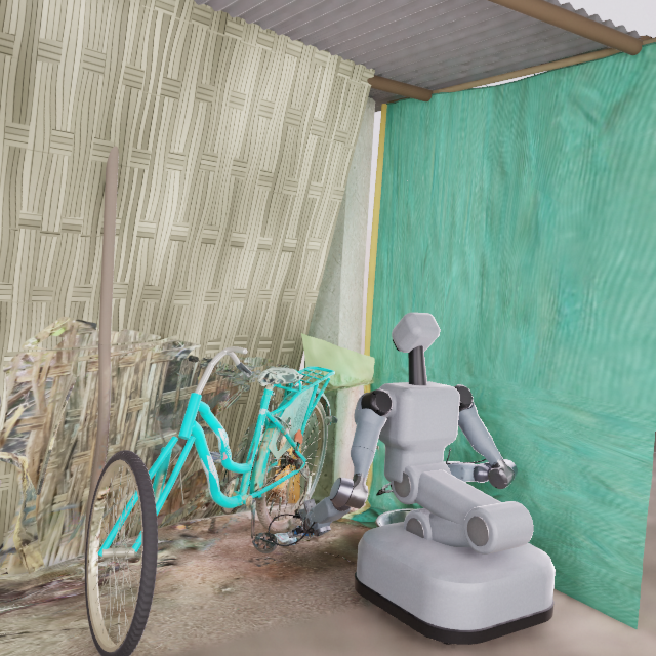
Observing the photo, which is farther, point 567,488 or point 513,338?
point 513,338

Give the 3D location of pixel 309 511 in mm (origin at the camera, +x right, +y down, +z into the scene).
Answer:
(-76, 736, 2945)

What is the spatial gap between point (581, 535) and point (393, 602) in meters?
0.84

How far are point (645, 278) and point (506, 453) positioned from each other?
991 mm

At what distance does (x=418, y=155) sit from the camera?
11.841 ft

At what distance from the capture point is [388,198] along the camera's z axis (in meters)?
3.77

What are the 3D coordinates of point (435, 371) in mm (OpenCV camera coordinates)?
(514, 209, 3538)

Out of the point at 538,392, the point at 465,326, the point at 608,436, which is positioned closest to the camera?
the point at 608,436

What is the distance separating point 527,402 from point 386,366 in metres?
0.85

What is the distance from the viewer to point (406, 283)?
144.26 inches

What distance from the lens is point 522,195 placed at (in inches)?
124.95

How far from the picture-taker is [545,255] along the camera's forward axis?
120.17 inches

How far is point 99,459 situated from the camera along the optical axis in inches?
108.39

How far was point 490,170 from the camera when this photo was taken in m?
3.35

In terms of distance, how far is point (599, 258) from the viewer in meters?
2.83

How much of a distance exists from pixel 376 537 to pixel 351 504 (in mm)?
225

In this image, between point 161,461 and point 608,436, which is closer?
point 161,461
